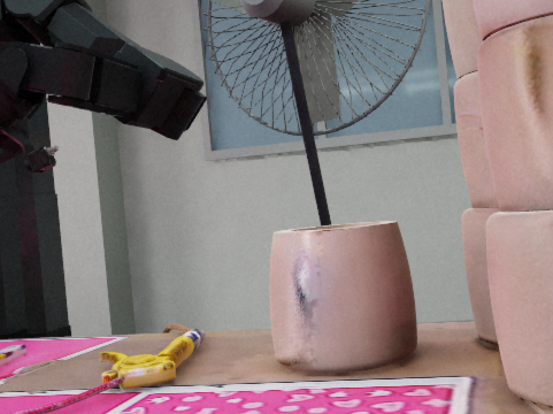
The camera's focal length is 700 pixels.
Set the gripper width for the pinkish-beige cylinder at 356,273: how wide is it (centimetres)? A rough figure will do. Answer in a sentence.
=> To fit around the pinkish-beige cylinder at 356,273, the fingers should spread 13 centimetres.
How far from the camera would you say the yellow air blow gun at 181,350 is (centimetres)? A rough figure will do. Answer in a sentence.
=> Along the camera's viewing axis, the yellow air blow gun at 181,350 is 70 centimetres out.
